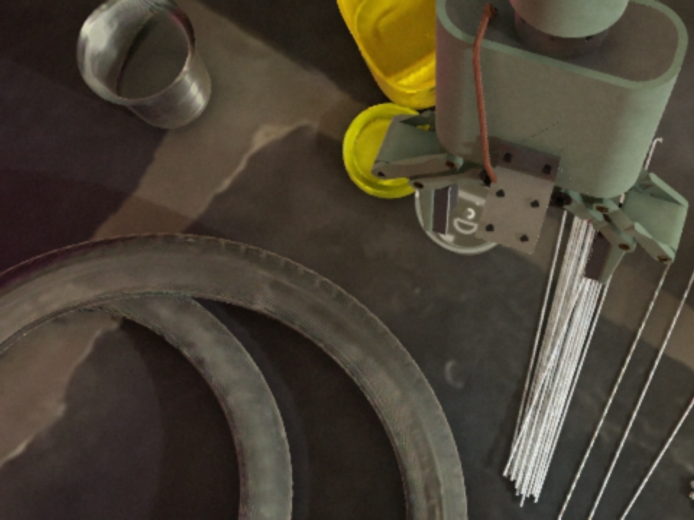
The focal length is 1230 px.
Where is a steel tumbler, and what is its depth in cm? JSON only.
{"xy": [133, 67], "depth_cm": 98.0}
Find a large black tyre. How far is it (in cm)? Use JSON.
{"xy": [395, 405], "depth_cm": 87.8}
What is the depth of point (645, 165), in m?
0.962
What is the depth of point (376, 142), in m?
0.973
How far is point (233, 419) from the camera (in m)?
0.896
